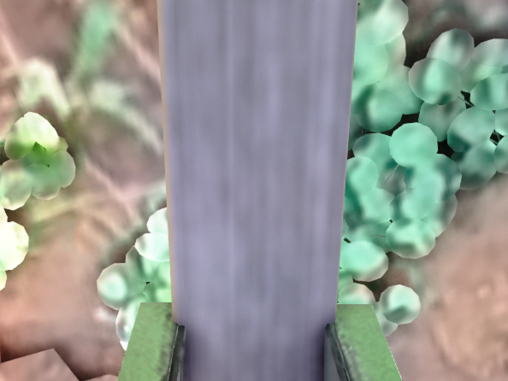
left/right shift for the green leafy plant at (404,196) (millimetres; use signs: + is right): +53
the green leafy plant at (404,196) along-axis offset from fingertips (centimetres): 9.5
